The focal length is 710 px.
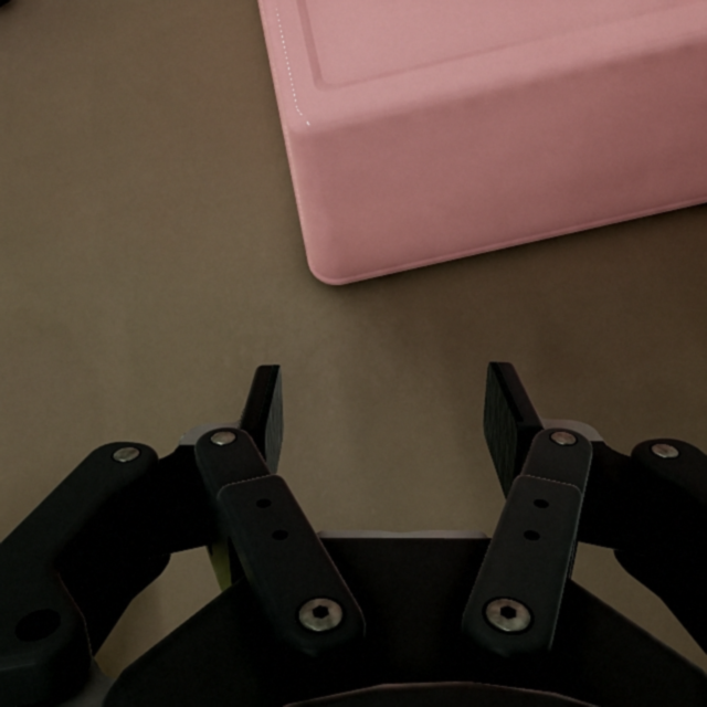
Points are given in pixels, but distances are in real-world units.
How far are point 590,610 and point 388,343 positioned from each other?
0.206 m

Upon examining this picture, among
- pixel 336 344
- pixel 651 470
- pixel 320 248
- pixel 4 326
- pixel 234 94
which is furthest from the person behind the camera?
pixel 234 94

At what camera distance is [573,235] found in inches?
12.18

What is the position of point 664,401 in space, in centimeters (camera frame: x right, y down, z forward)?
(12.5, 1.9, 28.5)

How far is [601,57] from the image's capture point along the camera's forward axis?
0.216m

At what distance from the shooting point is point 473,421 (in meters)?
0.291

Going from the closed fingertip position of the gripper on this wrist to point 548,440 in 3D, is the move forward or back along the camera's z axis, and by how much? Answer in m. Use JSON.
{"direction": "back", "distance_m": 0.050}

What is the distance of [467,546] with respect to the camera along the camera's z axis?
118 mm

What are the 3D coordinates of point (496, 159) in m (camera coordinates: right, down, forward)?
(0.051, -0.069, 0.252)

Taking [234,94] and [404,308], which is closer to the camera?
[404,308]

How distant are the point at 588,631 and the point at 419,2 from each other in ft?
0.657

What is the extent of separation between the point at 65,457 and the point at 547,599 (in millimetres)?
258

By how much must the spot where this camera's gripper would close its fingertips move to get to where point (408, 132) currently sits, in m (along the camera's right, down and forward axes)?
(0.010, -0.082, 0.035)

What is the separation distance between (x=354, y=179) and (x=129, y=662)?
0.674ft

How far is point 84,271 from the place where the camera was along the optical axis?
33.1 centimetres

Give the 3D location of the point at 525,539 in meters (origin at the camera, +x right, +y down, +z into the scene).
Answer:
(0.027, 0.029, 0.109)

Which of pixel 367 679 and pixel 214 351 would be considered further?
pixel 214 351

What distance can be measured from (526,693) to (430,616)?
42mm

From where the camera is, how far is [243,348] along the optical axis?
0.311 metres

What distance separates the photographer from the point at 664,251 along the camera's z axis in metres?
0.303

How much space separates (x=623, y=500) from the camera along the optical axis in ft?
0.453

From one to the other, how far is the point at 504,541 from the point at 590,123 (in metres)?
0.181

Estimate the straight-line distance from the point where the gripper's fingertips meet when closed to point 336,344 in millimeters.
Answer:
115

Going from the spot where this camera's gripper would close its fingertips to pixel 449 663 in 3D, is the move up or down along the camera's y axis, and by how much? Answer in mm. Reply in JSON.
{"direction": "down", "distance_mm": 32}

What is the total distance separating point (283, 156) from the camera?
337 mm

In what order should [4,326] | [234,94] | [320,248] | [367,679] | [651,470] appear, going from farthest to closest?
1. [234,94]
2. [4,326]
3. [320,248]
4. [651,470]
5. [367,679]

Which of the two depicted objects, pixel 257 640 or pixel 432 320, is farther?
pixel 432 320
